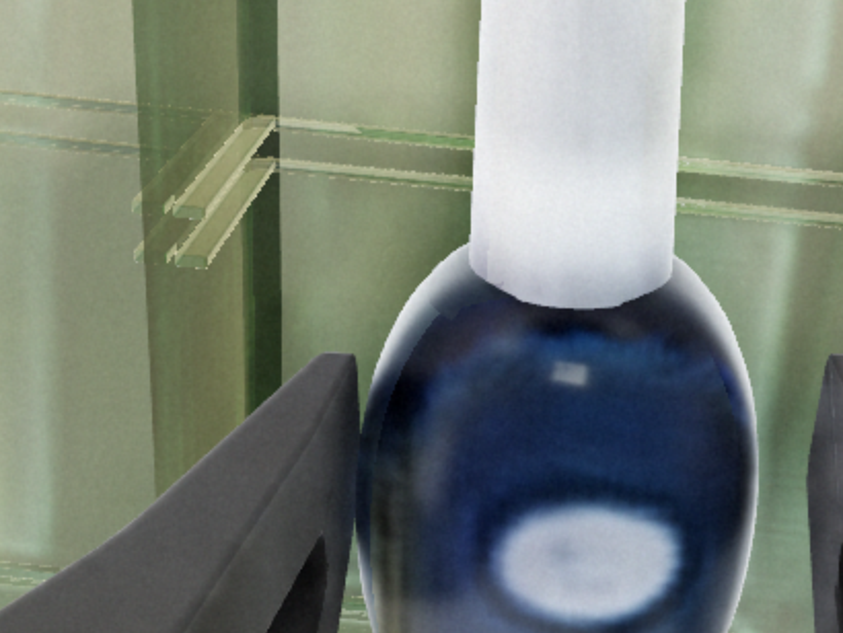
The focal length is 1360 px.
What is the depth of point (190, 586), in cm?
7.4
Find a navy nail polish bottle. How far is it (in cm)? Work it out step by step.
Location: (494, 514)
Opposite edges: (356, 476), (758, 476)
Size in the image = 758 − 356 = 402 px
Actual size ≈ 3.2 cm
Depth = focal length × actual size / size in the image = 1360 × 3.2 / 402 = 10.8 cm
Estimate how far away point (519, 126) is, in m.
0.10
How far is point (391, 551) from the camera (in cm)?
10.9
